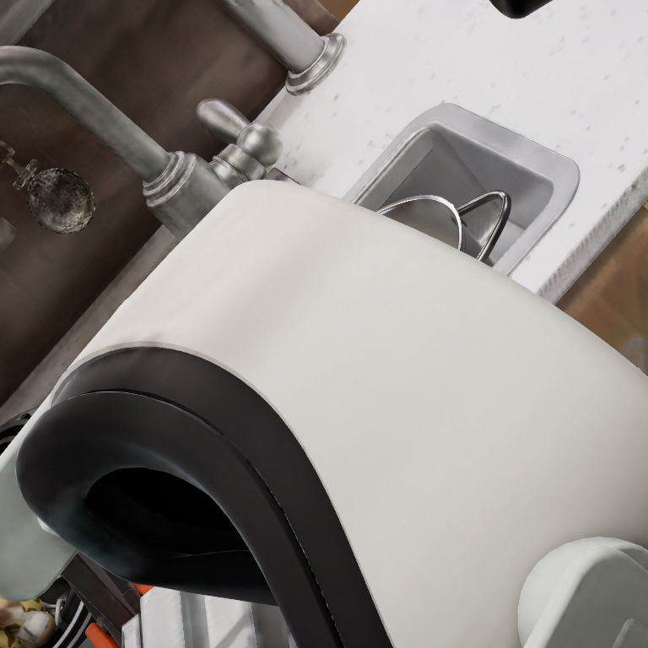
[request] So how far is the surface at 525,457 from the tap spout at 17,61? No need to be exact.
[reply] about 75 cm
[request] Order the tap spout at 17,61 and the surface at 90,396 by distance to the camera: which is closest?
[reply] the surface at 90,396
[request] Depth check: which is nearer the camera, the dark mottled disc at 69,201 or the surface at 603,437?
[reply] the surface at 603,437
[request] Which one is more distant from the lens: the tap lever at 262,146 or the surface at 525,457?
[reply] the tap lever at 262,146
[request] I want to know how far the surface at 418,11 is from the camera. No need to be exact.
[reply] about 124 cm
